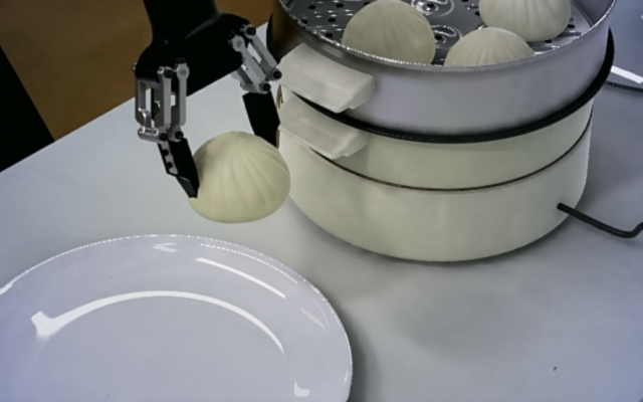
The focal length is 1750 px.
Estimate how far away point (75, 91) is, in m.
2.955
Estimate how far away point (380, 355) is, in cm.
141.4
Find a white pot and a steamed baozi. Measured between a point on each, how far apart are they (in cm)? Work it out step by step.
White pot: pixel (508, 150), depth: about 142.5 cm
Steamed baozi: pixel (235, 166), depth: about 125.8 cm
Gap across the image: about 21.5 cm
Depth gap = 142.5 - 125.8 = 16.7 cm
Straight-line distance = sqrt(gap across the image^2 + depth gap^2) = sqrt(21.5^2 + 16.7^2) = 27.2 cm
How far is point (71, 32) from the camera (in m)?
3.093
